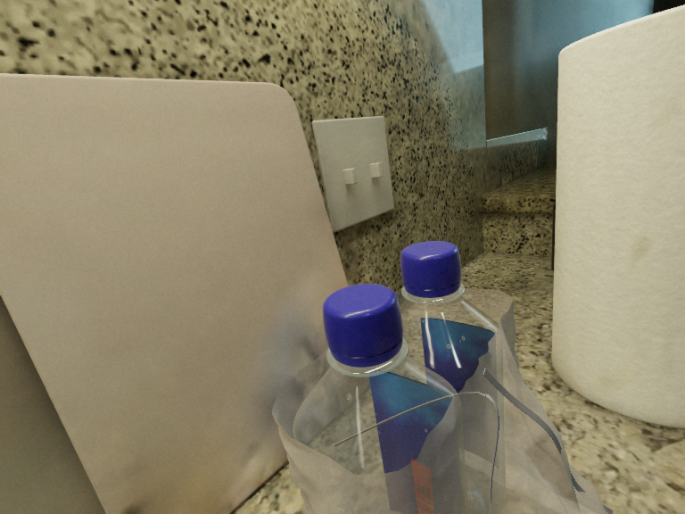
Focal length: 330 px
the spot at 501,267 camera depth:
23.2 inches
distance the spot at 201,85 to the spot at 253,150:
2.2 inches
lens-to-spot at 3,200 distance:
6.7 inches
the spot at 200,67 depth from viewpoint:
9.9 inches
